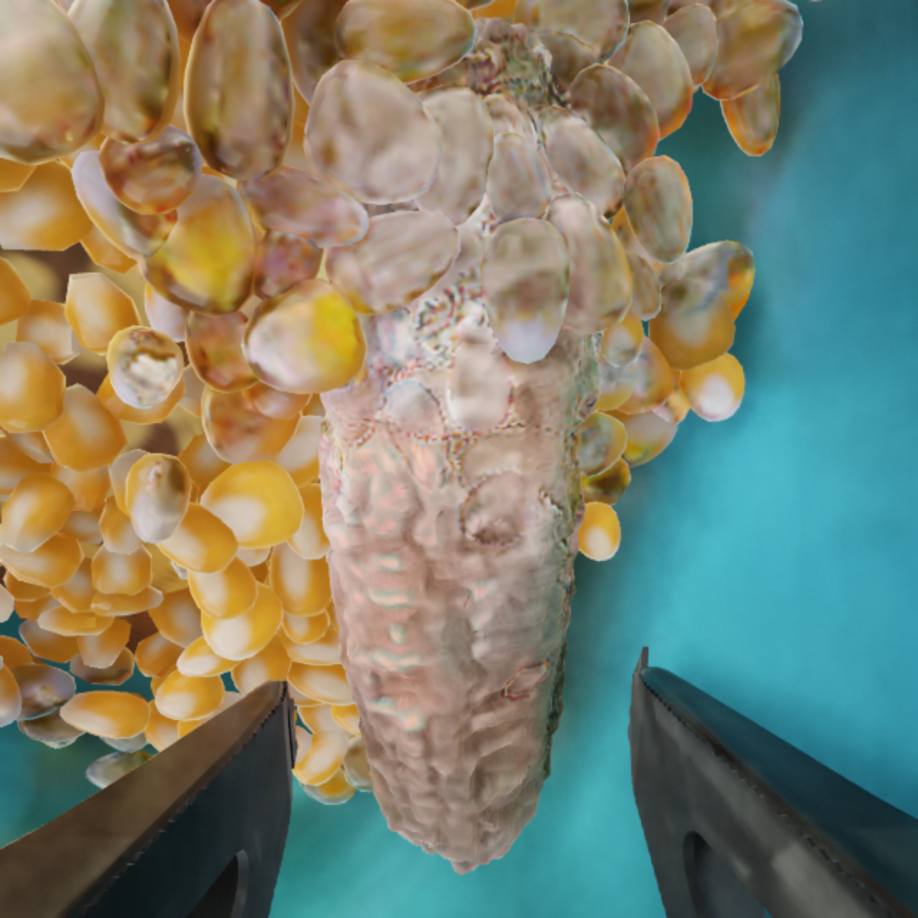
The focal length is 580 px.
Q1. Specify the displacement of the fingertips to the spot at pixel [276, 551], resolved along the gripper's left-right, up-down and forward-back axes.
A1. 26 mm left, 20 mm up, 8 mm forward.

Q2. Specify the displacement of the fingertips to the spot at pixel [674, 23], resolved along the gripper's left-right, up-down and forward-back axes.
A2. 24 mm right, 83 mm up, 14 mm forward.

Q3. Specify the displacement of the fingertips to the spot at pixel [831, 491], resolved along the gripper's left-right, up-down and forward-back axes.
A3. 48 mm right, 29 mm up, 7 mm forward.

